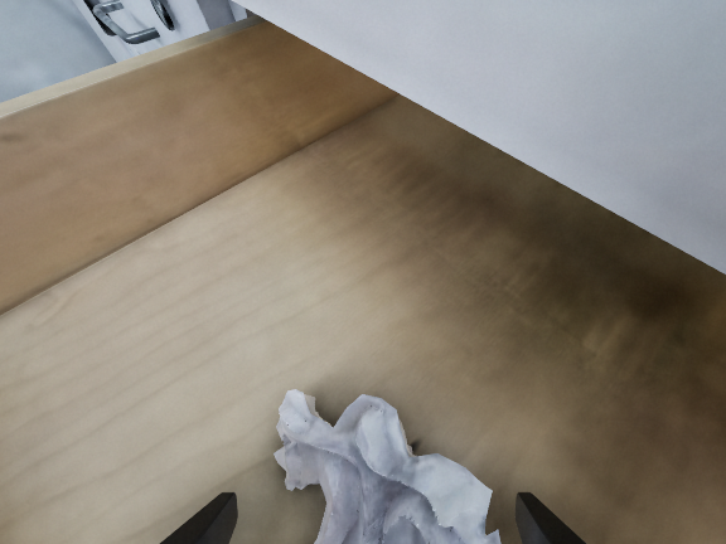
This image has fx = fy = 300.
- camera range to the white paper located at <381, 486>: 10.2cm
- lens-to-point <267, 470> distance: 13.5cm
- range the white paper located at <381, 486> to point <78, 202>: 21.0cm
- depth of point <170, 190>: 20.4cm
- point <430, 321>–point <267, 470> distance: 10.2cm
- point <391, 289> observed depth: 17.4cm
